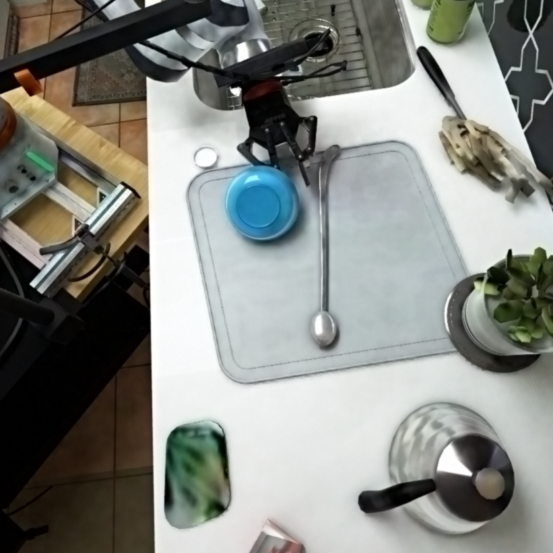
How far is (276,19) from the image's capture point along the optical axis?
3.834 feet

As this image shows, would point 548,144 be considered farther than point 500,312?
Yes

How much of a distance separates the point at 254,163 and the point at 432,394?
428 mm

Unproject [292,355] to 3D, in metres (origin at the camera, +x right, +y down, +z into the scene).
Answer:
(0.024, 0.114, 0.659)

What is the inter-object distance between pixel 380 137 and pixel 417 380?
1.331 feet

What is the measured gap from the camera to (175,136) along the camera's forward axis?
79.4cm

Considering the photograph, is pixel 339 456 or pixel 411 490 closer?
pixel 411 490

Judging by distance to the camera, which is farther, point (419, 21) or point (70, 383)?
point (70, 383)

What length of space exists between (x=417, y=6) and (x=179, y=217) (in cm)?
61.0

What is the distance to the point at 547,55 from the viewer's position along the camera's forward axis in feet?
2.097

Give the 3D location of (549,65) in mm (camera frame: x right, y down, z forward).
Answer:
(404, -312, 640)

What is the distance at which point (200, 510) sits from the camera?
61.0cm

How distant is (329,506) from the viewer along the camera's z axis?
1.972 feet

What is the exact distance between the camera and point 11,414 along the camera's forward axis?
137.3cm

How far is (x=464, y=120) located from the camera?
2.313 feet

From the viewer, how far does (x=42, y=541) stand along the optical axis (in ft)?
4.845

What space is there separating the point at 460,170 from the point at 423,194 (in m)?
0.073
